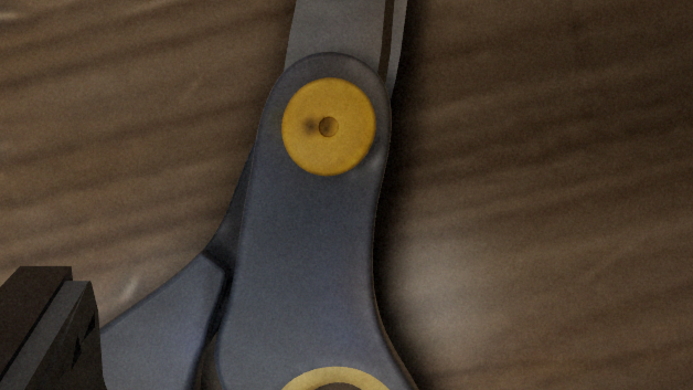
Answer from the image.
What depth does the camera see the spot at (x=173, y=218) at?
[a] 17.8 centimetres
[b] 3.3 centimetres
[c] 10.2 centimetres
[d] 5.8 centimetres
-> a
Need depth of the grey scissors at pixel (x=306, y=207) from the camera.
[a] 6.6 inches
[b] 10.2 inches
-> a
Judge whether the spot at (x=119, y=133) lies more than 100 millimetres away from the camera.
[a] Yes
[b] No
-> a
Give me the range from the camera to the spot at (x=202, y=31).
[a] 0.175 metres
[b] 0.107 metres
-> a
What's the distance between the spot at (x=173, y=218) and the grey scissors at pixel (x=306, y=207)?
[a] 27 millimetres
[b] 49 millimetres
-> a
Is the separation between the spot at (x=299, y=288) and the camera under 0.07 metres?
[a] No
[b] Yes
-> a
